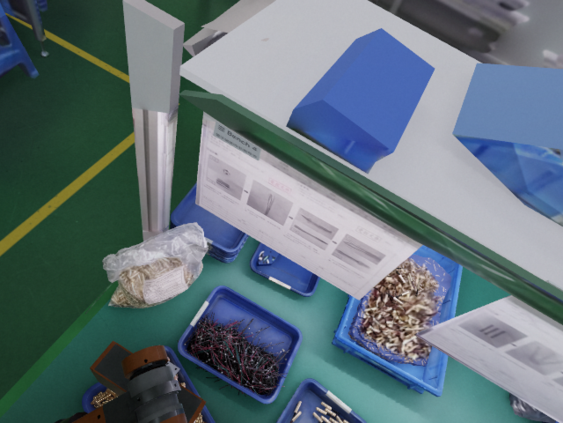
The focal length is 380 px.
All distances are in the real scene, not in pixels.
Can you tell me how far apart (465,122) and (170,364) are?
564 millimetres

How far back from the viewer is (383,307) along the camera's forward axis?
888 mm

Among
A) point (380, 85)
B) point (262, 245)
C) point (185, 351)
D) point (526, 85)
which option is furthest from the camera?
point (262, 245)

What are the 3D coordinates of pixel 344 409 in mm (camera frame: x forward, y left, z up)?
(765, -126, -395)

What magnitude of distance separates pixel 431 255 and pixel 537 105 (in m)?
0.63

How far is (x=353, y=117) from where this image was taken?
39.3cm

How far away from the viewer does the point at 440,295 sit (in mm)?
938

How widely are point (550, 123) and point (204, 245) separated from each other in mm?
594

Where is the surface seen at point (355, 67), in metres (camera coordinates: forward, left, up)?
(0.440, -0.086, 0.166)

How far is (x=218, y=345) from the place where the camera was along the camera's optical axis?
0.75 m

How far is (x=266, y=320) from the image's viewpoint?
2.760ft

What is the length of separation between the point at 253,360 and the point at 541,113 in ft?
2.06

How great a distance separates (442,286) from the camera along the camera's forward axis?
3.142 ft

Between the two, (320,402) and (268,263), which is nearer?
(320,402)

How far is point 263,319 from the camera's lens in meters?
0.84

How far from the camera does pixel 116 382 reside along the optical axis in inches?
20.58

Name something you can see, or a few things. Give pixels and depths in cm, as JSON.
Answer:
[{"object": "blue tray", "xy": [308, 393], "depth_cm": 78.1}]

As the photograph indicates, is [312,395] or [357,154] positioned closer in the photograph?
[357,154]
